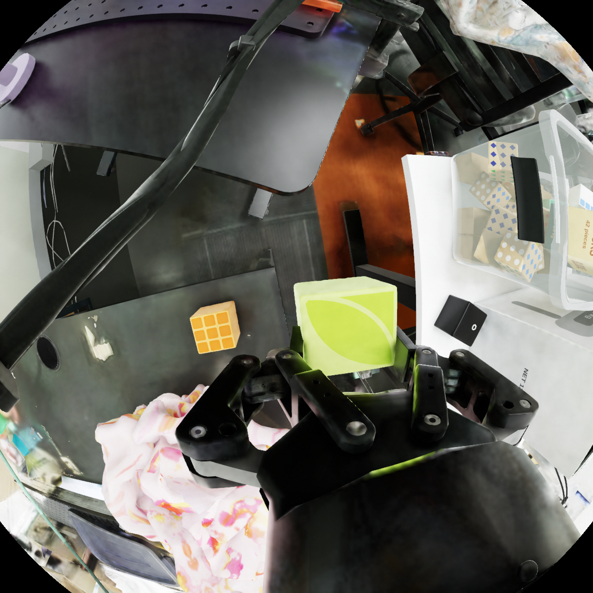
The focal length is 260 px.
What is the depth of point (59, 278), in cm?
2.8
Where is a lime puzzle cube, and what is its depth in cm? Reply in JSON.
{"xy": [346, 334], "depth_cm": 13.9}
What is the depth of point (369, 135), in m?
1.010
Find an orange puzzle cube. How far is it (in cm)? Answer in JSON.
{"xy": [205, 322], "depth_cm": 32.1}
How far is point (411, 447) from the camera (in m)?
0.064
